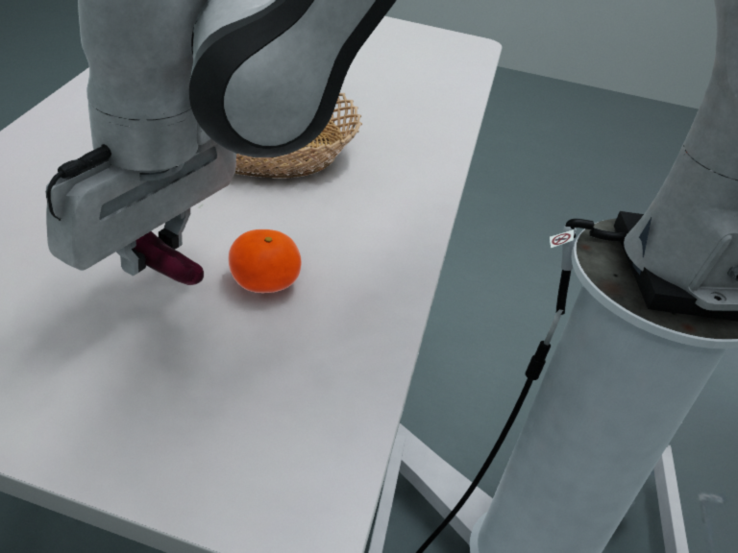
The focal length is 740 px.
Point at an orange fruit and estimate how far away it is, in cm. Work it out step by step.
Location: (253, 268)
Opposite edges: (228, 261), (301, 261)
Apparent size = 301 - 228 = 73 px
Physical size ~ 7.4 cm
Distance = focal length * physical size / apparent size = 740 * 7.4 / 73 = 75.0 cm
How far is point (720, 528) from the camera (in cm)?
150.8
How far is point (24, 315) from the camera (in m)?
0.70
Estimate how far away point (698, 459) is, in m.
1.65
